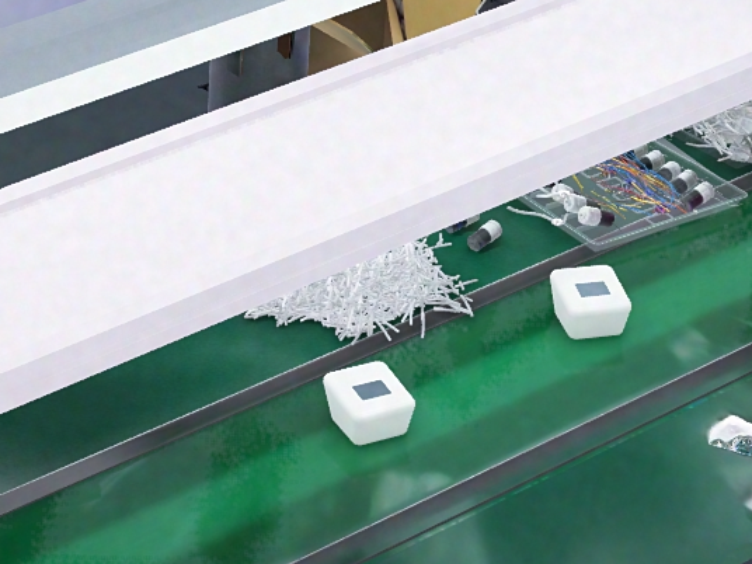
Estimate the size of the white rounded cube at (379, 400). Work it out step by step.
Physical size: about 10.7 cm
Edges: (331, 412), (408, 393)
Size in the image = sqrt((408 - 331)^2 + (412 - 393)^2) = 79 px
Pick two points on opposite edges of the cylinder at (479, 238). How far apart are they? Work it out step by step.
Physical size: about 5.7 cm
Edges: (469, 246), (499, 224)
Size in the image = sqrt((499 - 469)^2 + (246 - 224)^2) = 37 px
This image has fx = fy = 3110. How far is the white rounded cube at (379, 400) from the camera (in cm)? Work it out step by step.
Distance from the camera = focal length * physical size / size in the image = 3110 * 10.7 / 79 = 421.2 cm
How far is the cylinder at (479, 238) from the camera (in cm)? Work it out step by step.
Distance from the camera = focal length * physical size / size in the image = 3110 * 5.7 / 37 = 479.1 cm
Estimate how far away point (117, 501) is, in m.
4.000
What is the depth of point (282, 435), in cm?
415.2
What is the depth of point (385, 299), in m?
4.429
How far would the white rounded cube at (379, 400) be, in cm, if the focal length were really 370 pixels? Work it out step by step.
Distance from the camera = focal length * physical size / size in the image = 370 * 10.7 / 79 = 50.1 cm
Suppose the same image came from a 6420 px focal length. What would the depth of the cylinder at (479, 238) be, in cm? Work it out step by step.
Distance from the camera = focal length * physical size / size in the image = 6420 * 5.7 / 37 = 989.0 cm
